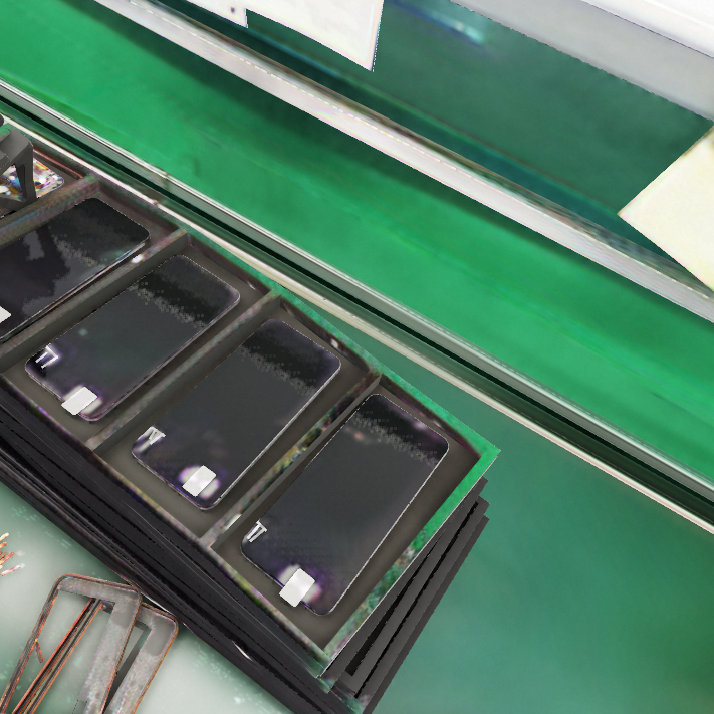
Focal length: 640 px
In this image, which is closer: the dark phone near (253, 405) or the spot at (262, 567)? Answer in a sentence.
Answer: It looks like the spot at (262, 567) is nearer.
Between the spot at (243, 219) and the spot at (417, 485), which is further from where the shot was taken? Tell me briefly.
Answer: Looks like the spot at (243, 219).
How much deeper does the spot at (201, 182) sit in the image than the spot at (693, 687)? Tell me briefly.
Answer: 11.6 in, approximately.
What distance separates the spot at (703, 462) from the camera? Tell me briefly.
Answer: Looks like 31.0 in.
Camera distance of the spot at (108, 666)? Answer in a sentence.
Answer: The depth is 21.8 in.
how far is it the dark phone near (253, 405) to the spot at (262, 567)
Tell me briefly.
Answer: ~4.8 in
